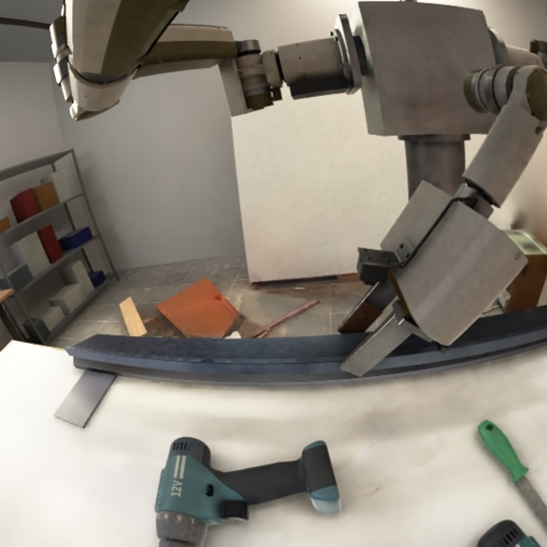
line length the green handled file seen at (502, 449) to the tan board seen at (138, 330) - 212.0 cm
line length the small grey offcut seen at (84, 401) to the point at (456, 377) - 69.4 cm
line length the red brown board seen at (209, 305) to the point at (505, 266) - 214.2 cm
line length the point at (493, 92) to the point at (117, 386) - 73.4 cm
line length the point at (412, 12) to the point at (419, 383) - 64.1 cm
